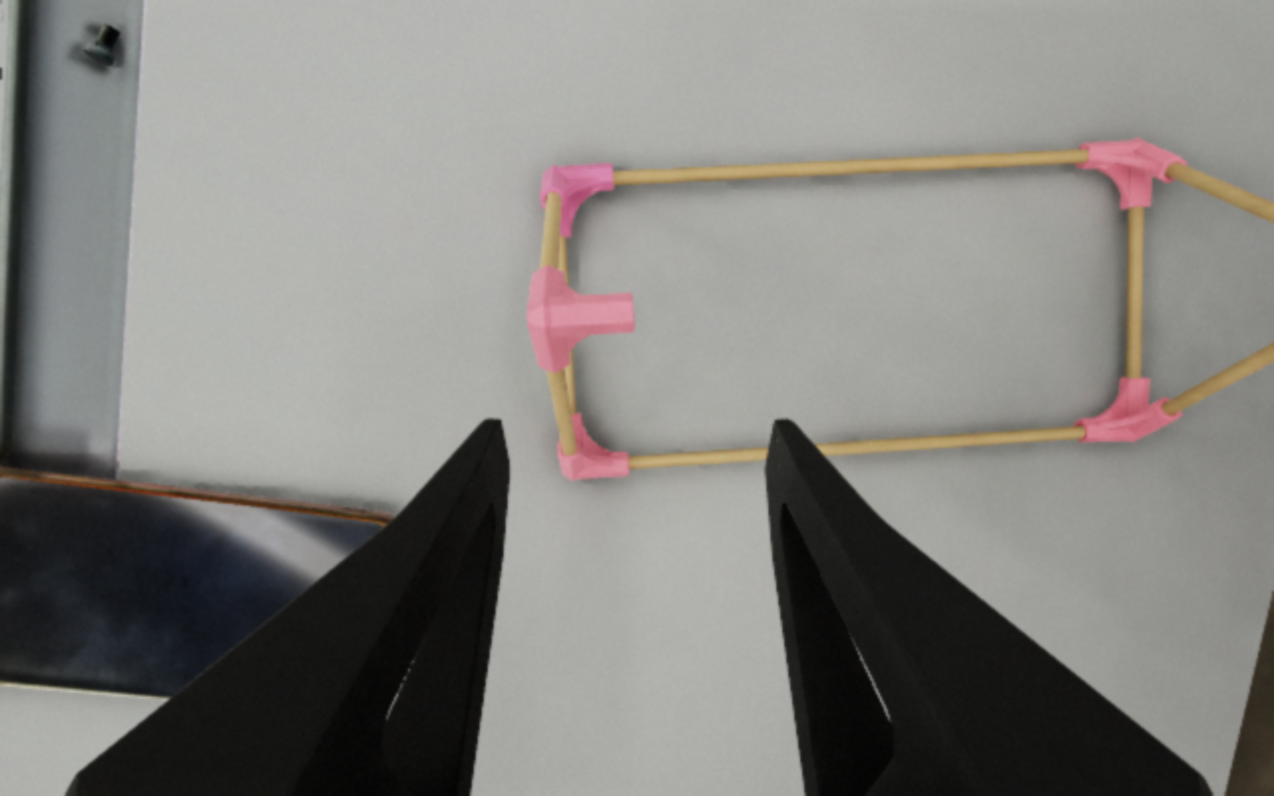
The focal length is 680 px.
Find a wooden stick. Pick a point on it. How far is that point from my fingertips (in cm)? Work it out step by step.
Where the fingertips would meet: pixel (637, 441), depth ≈ 12.6 cm
Wooden stick: pixel (709, 176), depth ≈ 23.7 cm
Ahead = object depth - fingertip depth = 23.7 - 12.6 = 11.1 cm
Right of the fingertips ≈ 2.5 cm
Down from the fingertips ≈ -8.6 cm
Total distance = √(ahead² + right² + down²) = √(11.1² + 2.5² + (-8.6)²) = 14.3 cm
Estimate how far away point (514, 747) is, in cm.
26.4
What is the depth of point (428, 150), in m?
0.238
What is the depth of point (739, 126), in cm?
24.3
